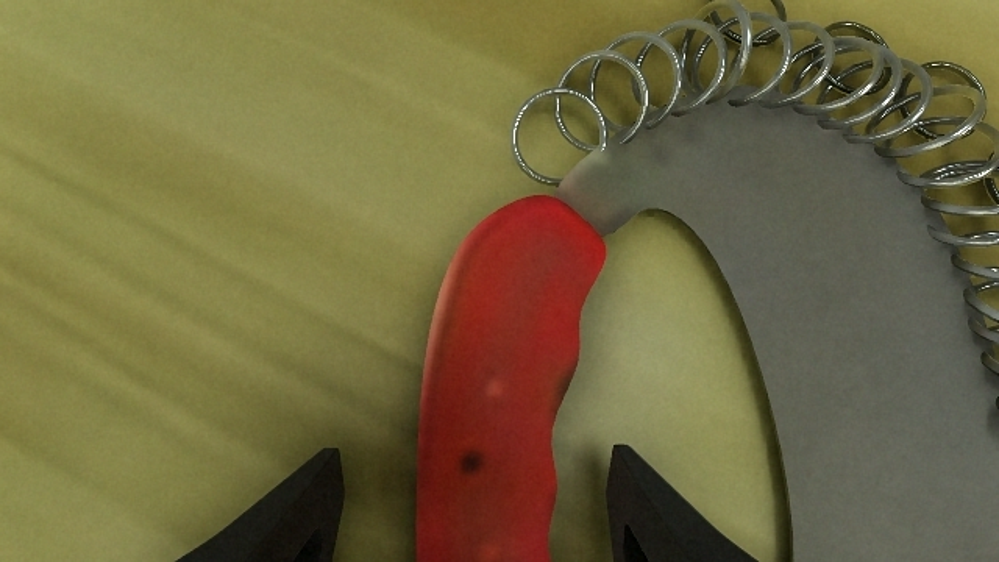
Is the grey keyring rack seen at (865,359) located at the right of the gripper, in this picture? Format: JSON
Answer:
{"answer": true}
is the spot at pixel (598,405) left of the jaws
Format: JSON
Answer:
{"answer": false}
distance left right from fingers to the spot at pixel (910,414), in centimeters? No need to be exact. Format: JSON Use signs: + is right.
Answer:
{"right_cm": 10}
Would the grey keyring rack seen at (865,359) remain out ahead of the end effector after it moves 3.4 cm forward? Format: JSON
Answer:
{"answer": false}
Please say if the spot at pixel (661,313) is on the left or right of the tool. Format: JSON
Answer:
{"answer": "right"}
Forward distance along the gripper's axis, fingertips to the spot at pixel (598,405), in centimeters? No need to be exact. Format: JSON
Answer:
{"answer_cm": 2}
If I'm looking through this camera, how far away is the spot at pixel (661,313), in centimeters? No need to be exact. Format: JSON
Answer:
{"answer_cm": 13}
